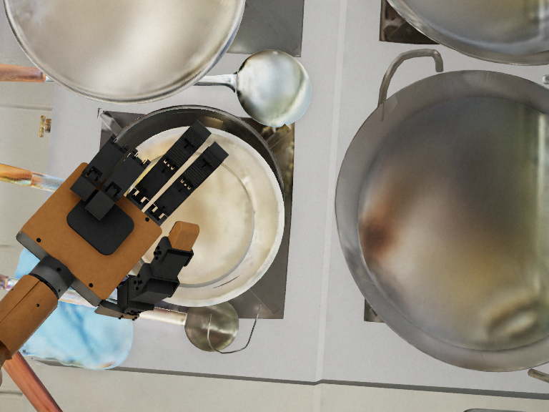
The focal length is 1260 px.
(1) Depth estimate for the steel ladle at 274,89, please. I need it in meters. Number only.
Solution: 1.9
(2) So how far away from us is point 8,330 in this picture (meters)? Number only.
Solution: 1.4
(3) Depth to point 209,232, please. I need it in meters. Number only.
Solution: 1.8
